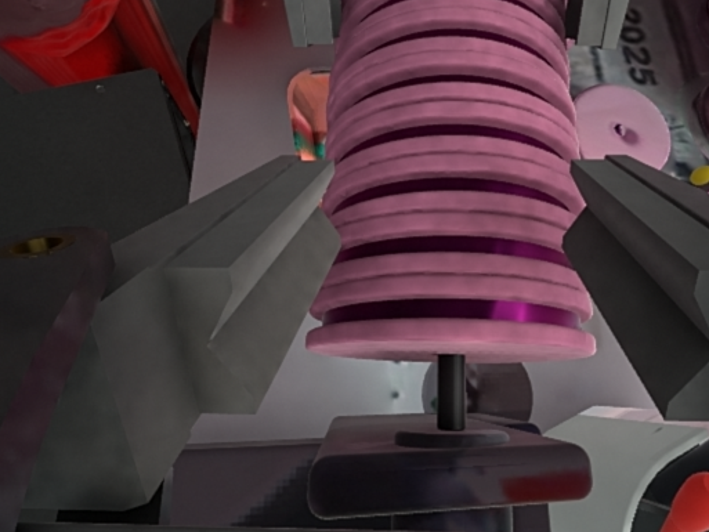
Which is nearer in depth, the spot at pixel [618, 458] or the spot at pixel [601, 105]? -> The spot at pixel [618, 458].
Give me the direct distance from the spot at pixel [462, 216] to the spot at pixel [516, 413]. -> About 205 mm.
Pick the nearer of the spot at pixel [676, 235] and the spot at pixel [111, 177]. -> The spot at pixel [676, 235].
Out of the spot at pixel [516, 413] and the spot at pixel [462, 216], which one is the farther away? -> The spot at pixel [516, 413].
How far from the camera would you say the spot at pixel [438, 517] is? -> About 120 mm.
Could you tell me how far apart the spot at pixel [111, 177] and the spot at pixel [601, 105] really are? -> About 482 mm.
